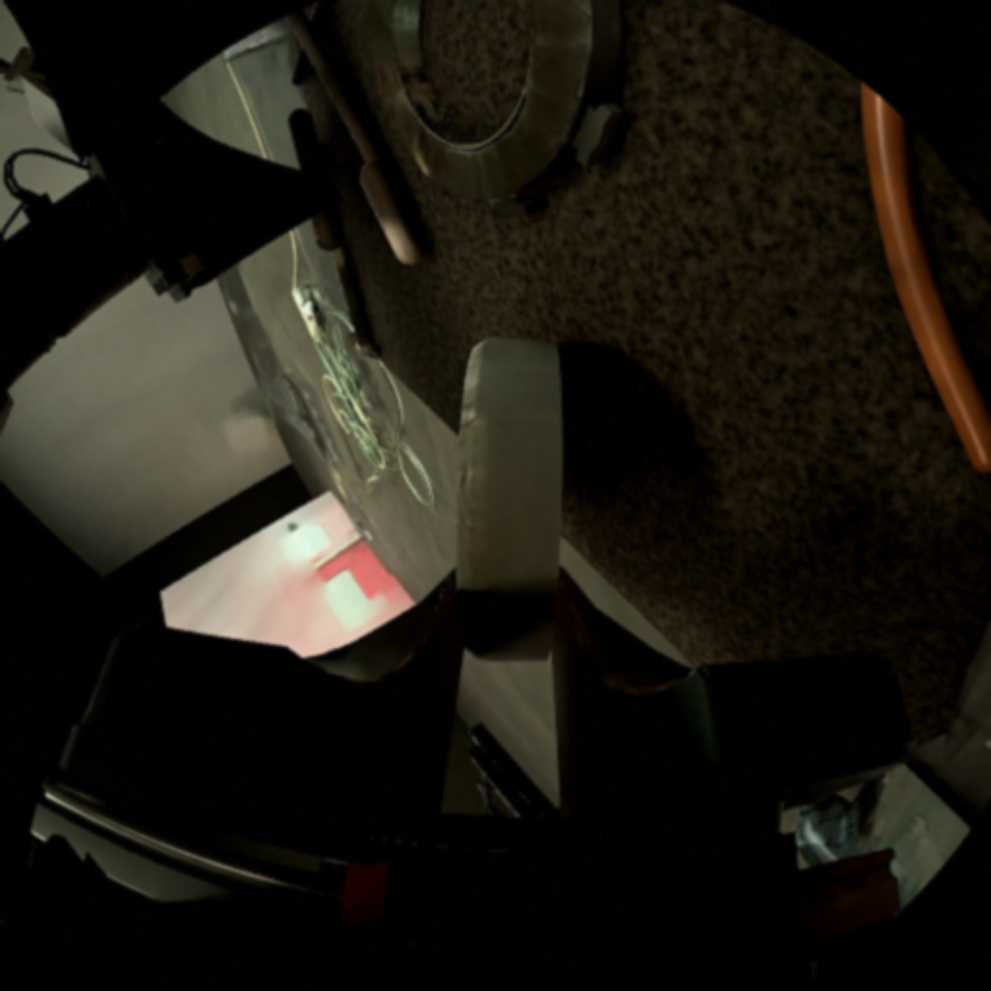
The gripper needs to line up with the circular metal ring near [556, 78]; what side-to-side move does that take (centimeters)? -> 0.8 centimeters right
Give me the fingertip distance to the metal rod near [304, 126]. I need it in centimeters. -> approximately 23.7 centimeters
How much approach distance remains between the fingertips and the circular metal ring near [556, 78] (centimeters)? -> approximately 5.4 centimeters
